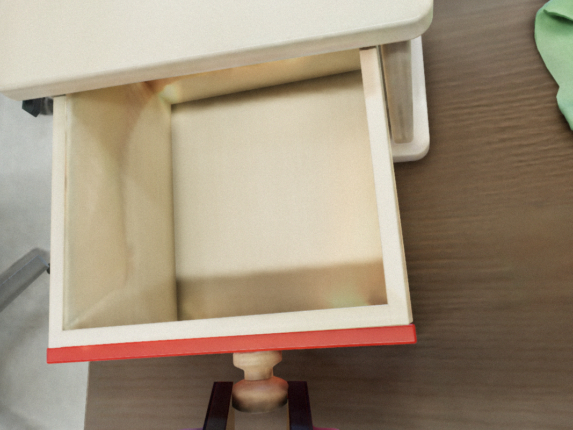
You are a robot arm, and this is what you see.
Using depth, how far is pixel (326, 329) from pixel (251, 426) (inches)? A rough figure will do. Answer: That's roughly 4 in.
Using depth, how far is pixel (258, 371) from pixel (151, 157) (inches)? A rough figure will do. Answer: That's roughly 4 in.
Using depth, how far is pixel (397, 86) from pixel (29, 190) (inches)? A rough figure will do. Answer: That's roughly 45 in.
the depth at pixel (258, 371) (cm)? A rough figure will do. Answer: Approximately 18 cm.
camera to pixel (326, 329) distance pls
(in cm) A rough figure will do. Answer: Estimated at 14 cm.
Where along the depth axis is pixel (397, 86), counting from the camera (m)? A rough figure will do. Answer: I'd estimate 0.19 m.
